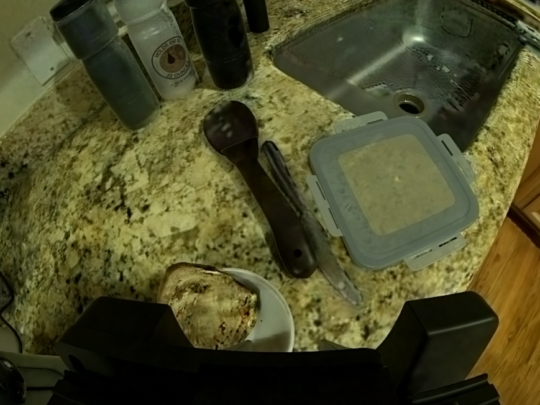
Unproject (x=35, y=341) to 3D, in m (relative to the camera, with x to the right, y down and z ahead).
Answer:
(-0.337, 0.201, 0.262)

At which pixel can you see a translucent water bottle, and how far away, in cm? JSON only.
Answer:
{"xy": [146, 37], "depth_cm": 30.5}

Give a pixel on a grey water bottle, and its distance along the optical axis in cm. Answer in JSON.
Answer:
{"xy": [96, 45], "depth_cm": 26.0}

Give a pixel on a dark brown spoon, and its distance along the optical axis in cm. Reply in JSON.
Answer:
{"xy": [232, 135], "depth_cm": 36.1}

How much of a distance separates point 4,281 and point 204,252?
13.61 inches

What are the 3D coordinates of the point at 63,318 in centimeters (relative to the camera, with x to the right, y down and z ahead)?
(-27.5, 15.6, 27.6)

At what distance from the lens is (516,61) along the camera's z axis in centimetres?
39.6

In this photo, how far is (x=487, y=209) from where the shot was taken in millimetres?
269

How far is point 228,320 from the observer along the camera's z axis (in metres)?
0.224

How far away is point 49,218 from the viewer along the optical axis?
1.159ft

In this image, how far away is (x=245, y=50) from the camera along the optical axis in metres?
0.364

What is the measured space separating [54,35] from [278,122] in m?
0.424

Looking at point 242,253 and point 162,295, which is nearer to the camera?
point 162,295

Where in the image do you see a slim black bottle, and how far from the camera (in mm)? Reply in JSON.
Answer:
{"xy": [255, 9], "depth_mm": 441}

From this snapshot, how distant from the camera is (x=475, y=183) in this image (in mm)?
286

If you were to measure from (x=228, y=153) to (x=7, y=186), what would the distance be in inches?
19.27

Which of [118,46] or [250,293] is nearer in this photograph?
[250,293]

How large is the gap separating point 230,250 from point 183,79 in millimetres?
277

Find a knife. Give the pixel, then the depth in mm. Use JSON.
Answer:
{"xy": [319, 240], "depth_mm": 282}

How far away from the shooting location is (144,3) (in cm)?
26.4

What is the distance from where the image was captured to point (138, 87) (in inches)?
13.72

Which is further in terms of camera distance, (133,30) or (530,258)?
(530,258)
